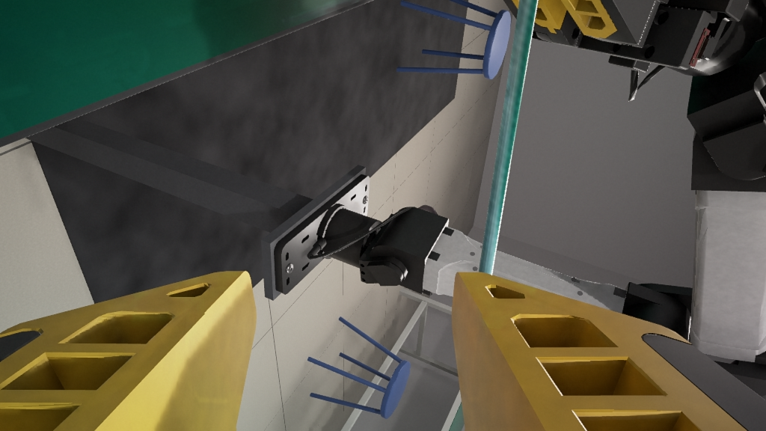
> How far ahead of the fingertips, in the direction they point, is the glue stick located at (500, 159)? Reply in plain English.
Moving straight along its axis, the tool tip reaches the level of the glue stick located at (500, 159) after 13.8 centimetres.
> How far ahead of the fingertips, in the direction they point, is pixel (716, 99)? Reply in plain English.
Only counting the approach direction, pixel (716, 99) is forward of the fingertip plane by 20.8 centimetres.
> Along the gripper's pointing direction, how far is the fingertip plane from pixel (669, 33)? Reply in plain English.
Along the tool axis, pixel (669, 33) sits beyond the tool tip by 15.6 centimetres.
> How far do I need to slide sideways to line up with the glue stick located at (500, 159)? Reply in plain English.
In the left-right direction, the glue stick located at (500, 159) is displaced from the claw by 6.2 centimetres right.
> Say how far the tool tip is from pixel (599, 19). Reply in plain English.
The gap from the gripper tips to pixel (599, 19) is around 18.5 centimetres.
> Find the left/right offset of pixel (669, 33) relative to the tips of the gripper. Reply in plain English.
Relative to the jaws, the side-to-side position of pixel (669, 33) is 13.2 centimetres right.
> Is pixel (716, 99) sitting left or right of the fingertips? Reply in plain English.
Relative to my fingers, pixel (716, 99) is on my right.
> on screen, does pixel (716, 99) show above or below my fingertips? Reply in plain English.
In the photo, pixel (716, 99) is above the fingertips.
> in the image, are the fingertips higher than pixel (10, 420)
Yes.
